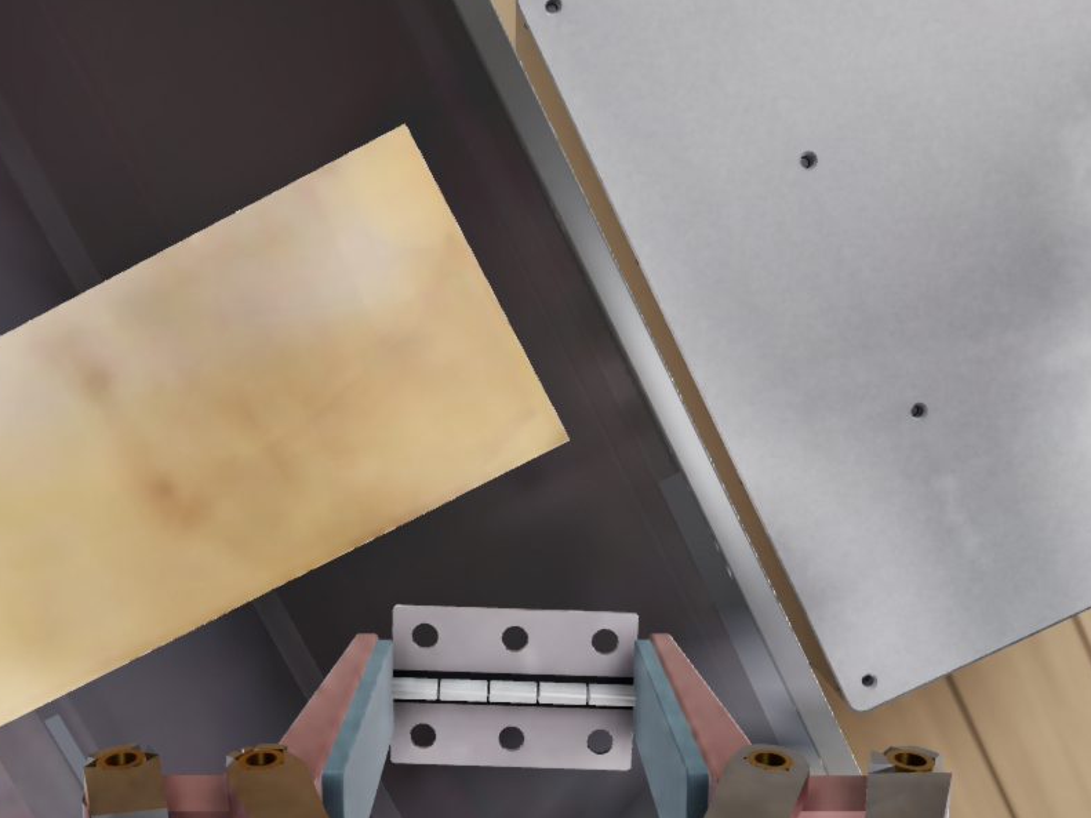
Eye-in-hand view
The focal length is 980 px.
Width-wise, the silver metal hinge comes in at 0.033 m.
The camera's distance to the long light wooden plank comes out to 0.221 m.
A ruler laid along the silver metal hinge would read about 0.048 m.
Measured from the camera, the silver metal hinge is 0.194 m away.
